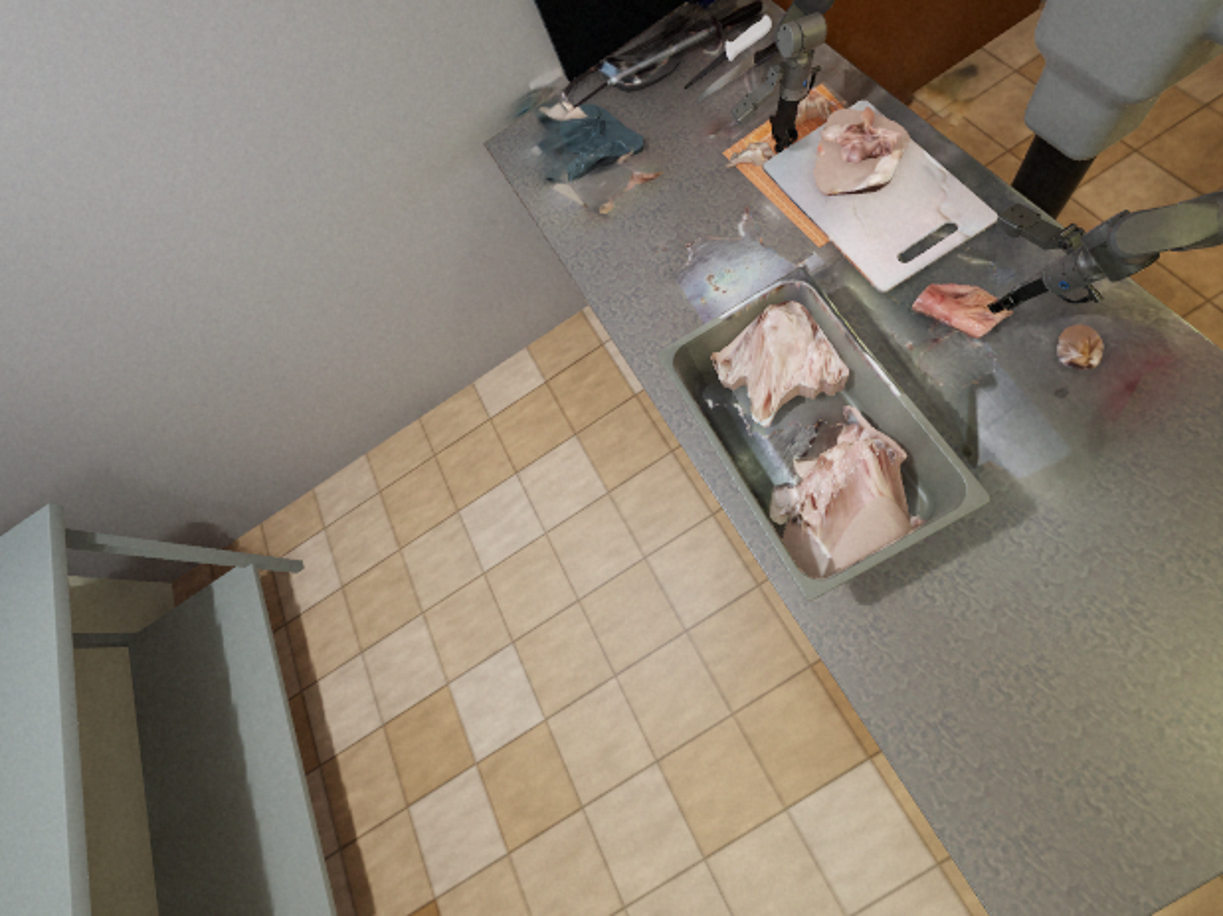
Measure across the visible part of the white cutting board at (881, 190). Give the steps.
True size ~ 30.0 cm
Edges: (829, 241), (924, 150)
Size in the image = sqrt((924 - 829)**2 + (241 - 150)**2) = 132 px
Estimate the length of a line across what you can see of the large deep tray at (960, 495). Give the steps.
True size ~ 52.9 cm
Edges: (746, 298), (899, 551)
Size in the image = sqrt((899 - 746)**2 + (551 - 298)**2) = 296 px
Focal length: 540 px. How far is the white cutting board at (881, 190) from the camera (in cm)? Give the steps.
Depth = focal length * true size / size in the image = 540 * 30.0 / 132 = 122.7 cm
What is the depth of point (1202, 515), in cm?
88.5
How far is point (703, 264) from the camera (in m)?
1.279
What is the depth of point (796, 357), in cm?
104.3
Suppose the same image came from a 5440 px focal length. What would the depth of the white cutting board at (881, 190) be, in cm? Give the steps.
Depth = focal length * true size / size in the image = 5440 * 30.0 / 132 = 1236.4 cm
